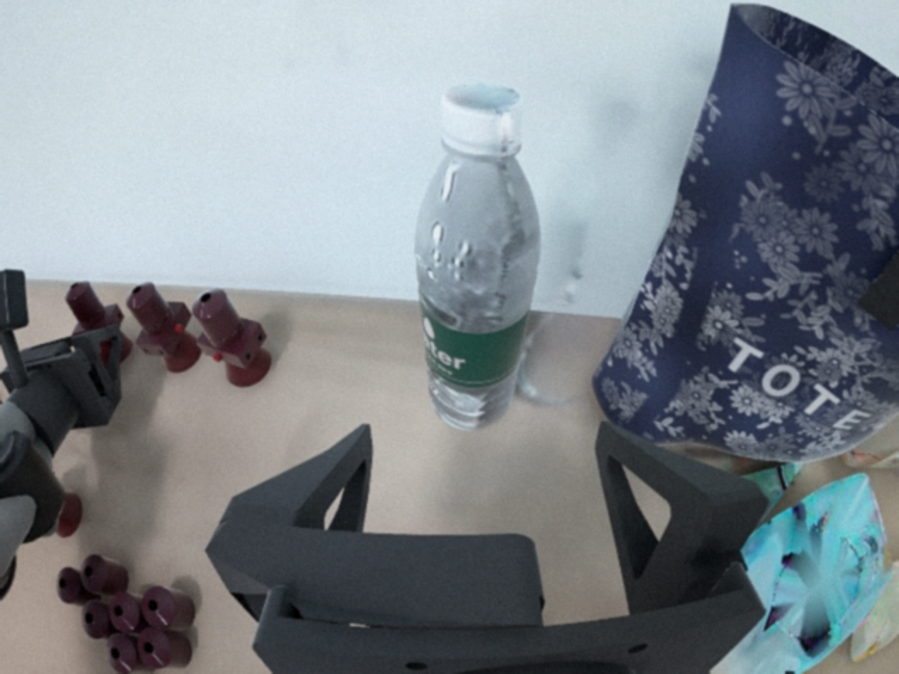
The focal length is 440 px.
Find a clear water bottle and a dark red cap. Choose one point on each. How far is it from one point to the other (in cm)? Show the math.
Clear water bottle: pixel (472, 340), depth ≈ 21.9 cm
Dark red cap: pixel (96, 575), depth ≈ 20.6 cm
Difference across the image ≈ 30.7 cm
Depth difference = 21.9 - 20.6 = 1.3 cm
Distance = √(difference across the image² + depth difference²) = √(30.7² + 1.3²) = 30.7 cm
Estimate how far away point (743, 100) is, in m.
0.117
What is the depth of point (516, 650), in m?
0.060
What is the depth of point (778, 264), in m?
0.149
